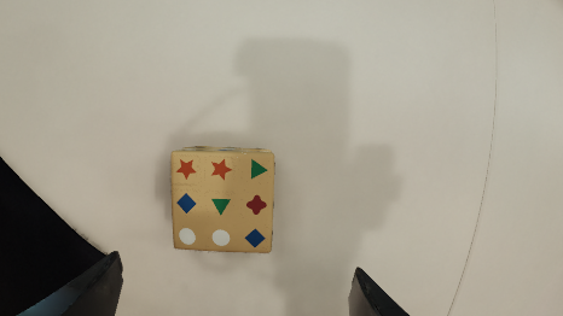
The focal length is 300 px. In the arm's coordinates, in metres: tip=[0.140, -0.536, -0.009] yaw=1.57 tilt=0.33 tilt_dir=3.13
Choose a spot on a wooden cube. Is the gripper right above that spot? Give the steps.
Wooden cube: at (214, 185)
Going straight down, the gripper lands at: (240, 230)
Error right in the image ~ -0.016 m
Error up in the image ~ 0.025 m
Image right, in the arm's axes = (cos(yaw), sin(yaw)) = (cos(1.57), sin(1.57)) = (0.001, 1.000)
Image up, in the arm's axes = (-sin(yaw), cos(yaw)) = (-1.000, 0.001)
Move = error right * image right + error up * image up = -0.016 * (0.001, 1.000) + 0.025 * (-1.000, 0.001) = (-0.025, -0.016) m
Goal = tip + move = (0.140, -0.536) + (-0.025, -0.016) = (0.115, -0.552) m
Distance to move = sqrt((-0.025)**2 + (-0.016)**2) = 0.030 m
Lined up (within 0.02 m)? 0.030 >= 0.02, so no
